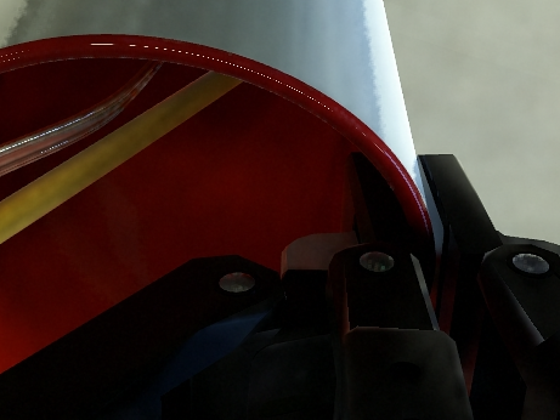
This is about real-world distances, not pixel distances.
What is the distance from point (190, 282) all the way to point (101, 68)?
12.5 centimetres

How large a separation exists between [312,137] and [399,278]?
0.311 feet

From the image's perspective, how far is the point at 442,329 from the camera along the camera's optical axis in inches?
5.69

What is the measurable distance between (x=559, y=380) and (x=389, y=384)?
0.019m

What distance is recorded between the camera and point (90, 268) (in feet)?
0.649

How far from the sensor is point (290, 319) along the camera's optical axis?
12.1 centimetres

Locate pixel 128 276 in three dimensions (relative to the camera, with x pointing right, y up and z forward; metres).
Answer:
(-0.032, -0.014, 0.200)

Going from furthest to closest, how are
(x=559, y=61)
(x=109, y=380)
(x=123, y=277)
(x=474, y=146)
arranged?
(x=474, y=146)
(x=559, y=61)
(x=123, y=277)
(x=109, y=380)

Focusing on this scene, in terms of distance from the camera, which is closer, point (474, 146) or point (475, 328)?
point (475, 328)

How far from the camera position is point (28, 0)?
0.431ft

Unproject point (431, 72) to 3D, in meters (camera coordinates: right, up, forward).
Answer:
(0.056, 0.051, 0.361)

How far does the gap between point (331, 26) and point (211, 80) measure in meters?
0.055

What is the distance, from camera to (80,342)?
0.105 meters

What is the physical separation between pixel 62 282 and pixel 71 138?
0.121 feet

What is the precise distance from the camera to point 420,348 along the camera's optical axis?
0.327 ft

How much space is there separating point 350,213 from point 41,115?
0.084m

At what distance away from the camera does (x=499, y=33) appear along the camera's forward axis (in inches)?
13.72

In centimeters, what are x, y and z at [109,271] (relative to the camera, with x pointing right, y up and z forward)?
(-3.5, -1.3, 19.9)

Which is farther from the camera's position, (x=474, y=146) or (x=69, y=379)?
(x=474, y=146)

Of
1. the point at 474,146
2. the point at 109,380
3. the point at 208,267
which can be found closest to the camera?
the point at 109,380

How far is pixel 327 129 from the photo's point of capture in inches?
8.24

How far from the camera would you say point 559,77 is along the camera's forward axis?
1.184 ft

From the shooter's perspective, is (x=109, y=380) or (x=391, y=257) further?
(x=391, y=257)
